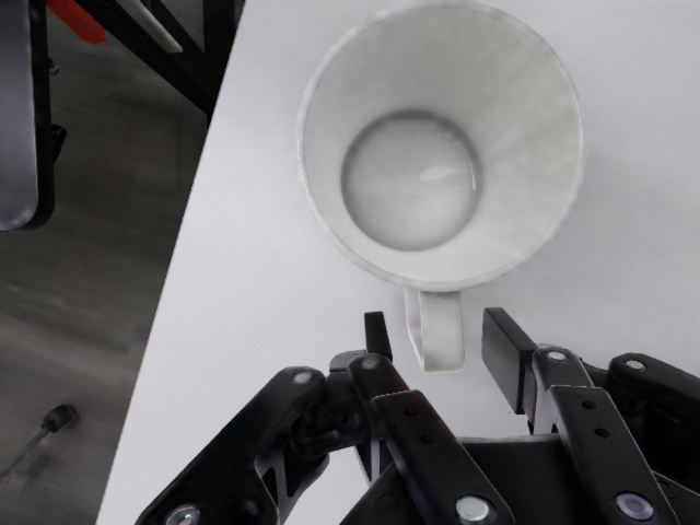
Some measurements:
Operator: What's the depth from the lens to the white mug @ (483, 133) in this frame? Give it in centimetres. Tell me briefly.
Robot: Roughly 20.3 cm from the viewpoint.
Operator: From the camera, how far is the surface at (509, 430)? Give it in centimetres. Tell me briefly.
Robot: 23.8 cm or so.
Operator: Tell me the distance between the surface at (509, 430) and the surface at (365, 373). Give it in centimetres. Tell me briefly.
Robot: That's roughly 15.6 cm.
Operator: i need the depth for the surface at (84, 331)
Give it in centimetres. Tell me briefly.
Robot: I'd estimate 110.7 cm.
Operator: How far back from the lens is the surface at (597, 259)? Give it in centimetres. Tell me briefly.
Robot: 23.4 cm.
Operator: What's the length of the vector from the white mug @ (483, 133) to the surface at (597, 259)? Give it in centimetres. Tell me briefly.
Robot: Close to 9.5 cm.
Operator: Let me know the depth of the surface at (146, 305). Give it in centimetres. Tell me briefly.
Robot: Around 110.3 cm.
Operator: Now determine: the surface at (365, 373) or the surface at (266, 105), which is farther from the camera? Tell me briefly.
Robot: Looks like the surface at (266, 105).
